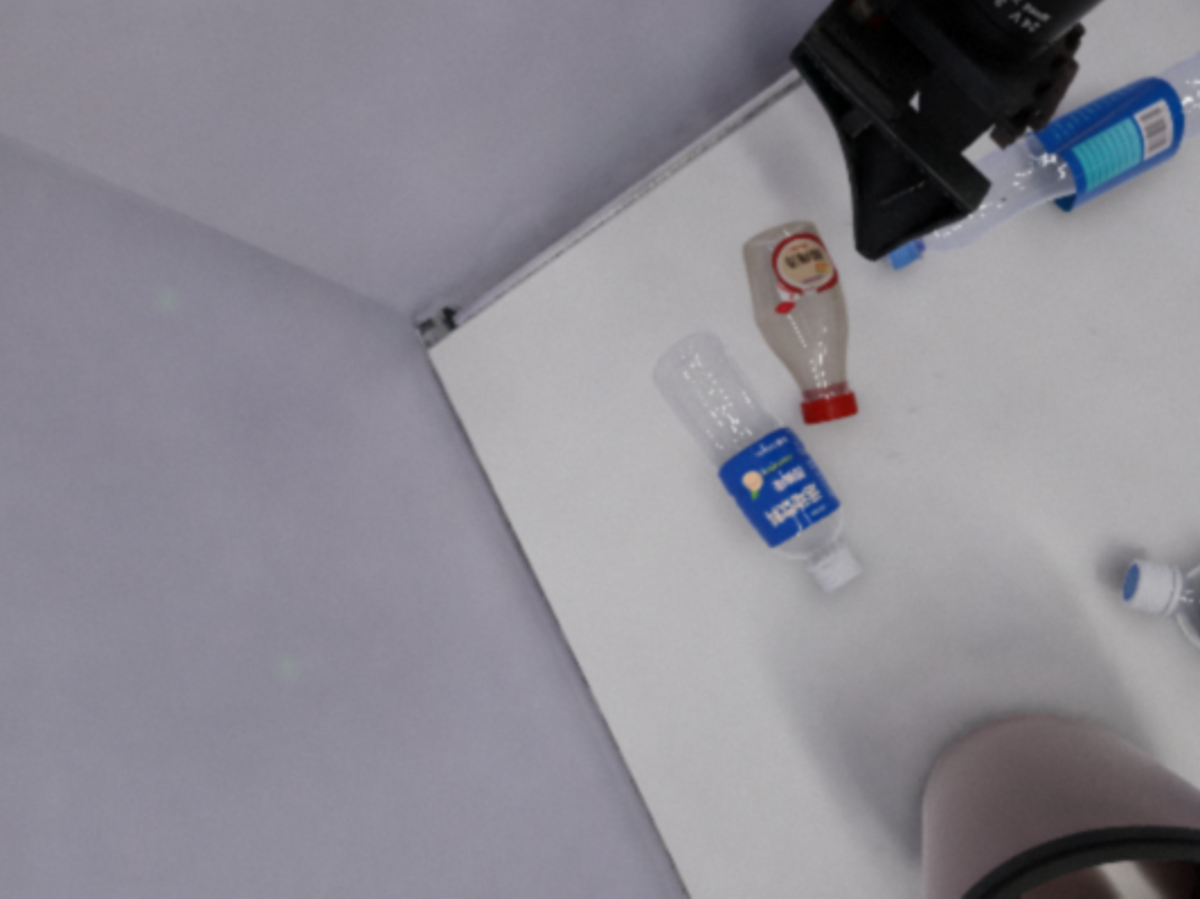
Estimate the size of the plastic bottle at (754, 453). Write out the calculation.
Real span ≈ 19.3 cm
Endpoints: (678, 340), (829, 562)
Span in pixels = √((829 − 678)² + (562 − 340)²) = 268 px
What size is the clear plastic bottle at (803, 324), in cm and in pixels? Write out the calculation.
Real span ≈ 13.3 cm
Endpoints: (779, 225), (824, 405)
Span in pixels = √((824 − 779)² + (405 − 225)²) = 186 px
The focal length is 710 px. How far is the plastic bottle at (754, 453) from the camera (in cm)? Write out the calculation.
Distance from the camera = focal length × real span ÷ span in pixels = 710 × 19.3 ÷ 268 = 51.1 cm
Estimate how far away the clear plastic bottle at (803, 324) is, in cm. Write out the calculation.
Distance from the camera = focal length × real span ÷ span in pixels = 710 × 13.3 ÷ 186 = 50.8 cm
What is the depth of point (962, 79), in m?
0.287
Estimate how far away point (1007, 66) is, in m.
0.288
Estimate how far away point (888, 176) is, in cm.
33.1
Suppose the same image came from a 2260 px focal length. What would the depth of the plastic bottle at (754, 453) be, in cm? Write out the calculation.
Distance from the camera = focal length × real span ÷ span in pixels = 2260 × 19.3 ÷ 268 = 162.8 cm
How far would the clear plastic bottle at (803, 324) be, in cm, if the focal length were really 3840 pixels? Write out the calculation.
Distance from the camera = focal length × real span ÷ span in pixels = 3840 × 13.3 ÷ 186 = 274.6 cm
